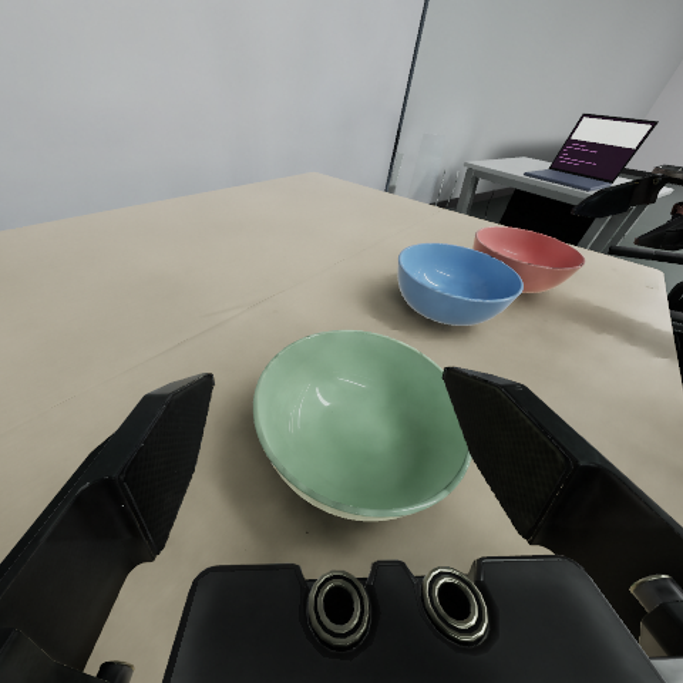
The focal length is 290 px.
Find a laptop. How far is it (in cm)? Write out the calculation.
Pixel: (609, 152)
Edge pixels: (572, 129), (618, 176)
Span in pixels = √((618 − 572)² + (176 − 129)²) = 66 px
Real span ≈ 30.0 cm
Depth = focal length × real span / span in pixels = 290 × 30.0 / 66 = 131.8 cm
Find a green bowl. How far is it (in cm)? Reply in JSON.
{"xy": [367, 409], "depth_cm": 23.8}
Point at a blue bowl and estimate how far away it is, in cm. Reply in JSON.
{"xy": [477, 290], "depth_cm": 37.0}
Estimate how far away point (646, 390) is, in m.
0.29
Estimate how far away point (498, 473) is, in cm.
7.7
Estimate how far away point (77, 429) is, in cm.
21.5
